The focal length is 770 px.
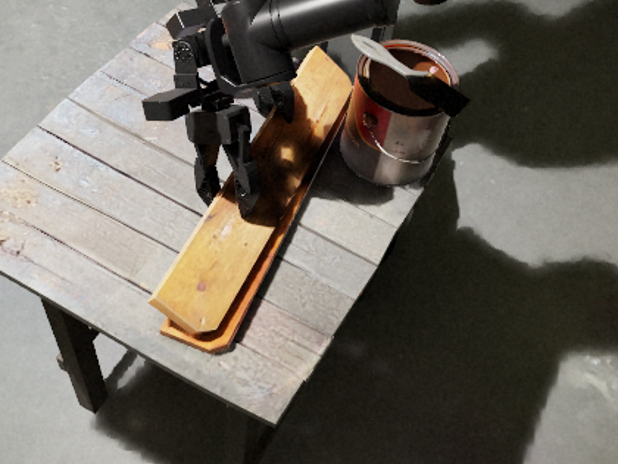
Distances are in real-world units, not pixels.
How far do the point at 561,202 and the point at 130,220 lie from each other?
62.28 inches

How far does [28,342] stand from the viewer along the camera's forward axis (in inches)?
78.60

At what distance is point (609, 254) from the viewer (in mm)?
2311

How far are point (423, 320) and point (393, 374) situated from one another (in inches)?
7.29

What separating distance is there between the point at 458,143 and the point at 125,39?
115.0 centimetres

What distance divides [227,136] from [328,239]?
10.31 inches

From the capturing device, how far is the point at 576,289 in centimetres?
222.9

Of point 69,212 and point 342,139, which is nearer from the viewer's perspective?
point 69,212

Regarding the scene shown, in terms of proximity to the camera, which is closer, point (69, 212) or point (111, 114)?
point (69, 212)

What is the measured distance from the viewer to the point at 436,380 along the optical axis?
2.035 meters

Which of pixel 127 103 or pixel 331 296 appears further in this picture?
pixel 127 103

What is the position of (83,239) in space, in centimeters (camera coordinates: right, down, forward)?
(-34.3, 1.0, 122.9)

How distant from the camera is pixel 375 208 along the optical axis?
4.311ft

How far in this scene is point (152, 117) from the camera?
41.25 inches

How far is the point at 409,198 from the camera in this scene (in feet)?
4.374

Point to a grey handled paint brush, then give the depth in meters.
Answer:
(449,105), 1.188 meters

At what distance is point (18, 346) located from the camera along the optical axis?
1988 mm

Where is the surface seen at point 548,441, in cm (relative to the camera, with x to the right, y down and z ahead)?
(62.0, 54.3, 197.2)
